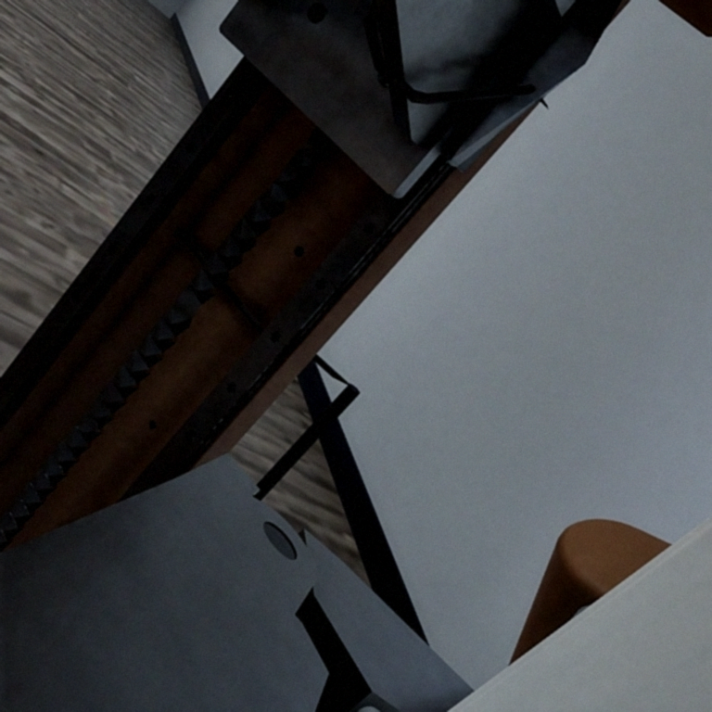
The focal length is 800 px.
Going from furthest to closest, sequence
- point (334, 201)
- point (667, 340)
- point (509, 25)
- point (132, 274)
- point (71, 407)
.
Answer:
1. point (667, 340)
2. point (71, 407)
3. point (132, 274)
4. point (334, 201)
5. point (509, 25)

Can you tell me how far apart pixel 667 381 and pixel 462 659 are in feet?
2.50

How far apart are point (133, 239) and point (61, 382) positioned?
0.12 m

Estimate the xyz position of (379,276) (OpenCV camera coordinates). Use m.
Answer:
(0.014, -0.046, 0.463)

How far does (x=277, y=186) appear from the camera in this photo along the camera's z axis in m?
0.46

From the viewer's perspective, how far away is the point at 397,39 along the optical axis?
307mm

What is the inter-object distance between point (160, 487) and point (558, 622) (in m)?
0.05

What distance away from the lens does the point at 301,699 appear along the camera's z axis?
0.06 m

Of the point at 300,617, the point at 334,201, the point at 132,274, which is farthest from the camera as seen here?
the point at 132,274

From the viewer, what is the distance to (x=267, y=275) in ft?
1.62

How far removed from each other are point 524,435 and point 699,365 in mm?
452

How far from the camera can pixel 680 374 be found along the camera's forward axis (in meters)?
1.72

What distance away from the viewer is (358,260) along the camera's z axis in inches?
16.94

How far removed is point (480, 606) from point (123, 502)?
186.6 cm

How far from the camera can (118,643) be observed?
5.0 centimetres

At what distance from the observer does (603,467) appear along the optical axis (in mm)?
1752

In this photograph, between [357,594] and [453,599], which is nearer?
[357,594]

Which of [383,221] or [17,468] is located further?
[17,468]

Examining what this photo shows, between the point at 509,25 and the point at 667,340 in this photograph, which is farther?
the point at 667,340

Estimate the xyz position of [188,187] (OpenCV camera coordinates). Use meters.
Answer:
(-0.101, -0.102, 0.485)

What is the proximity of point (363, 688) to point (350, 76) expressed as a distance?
0.37 metres

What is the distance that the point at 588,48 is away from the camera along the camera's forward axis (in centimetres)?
37.4

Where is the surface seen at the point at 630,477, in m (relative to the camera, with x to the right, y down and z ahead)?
(0.578, 0.257, 1.689)
